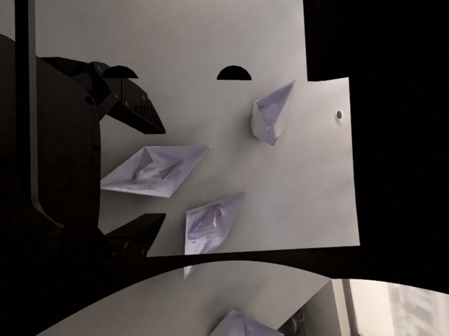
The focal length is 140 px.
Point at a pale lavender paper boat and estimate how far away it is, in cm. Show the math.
Position in the image: (131, 177)
Endpoints: (156, 145), (156, 195)
Span in pixels = 195 - 145 = 50 px
True span ≈ 8.2 cm
Depth = focal length · true span / span in pixels = 140 · 8.2 / 50 = 23.0 cm
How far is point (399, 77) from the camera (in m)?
0.012
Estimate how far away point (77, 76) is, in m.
0.076
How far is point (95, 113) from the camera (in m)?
0.067
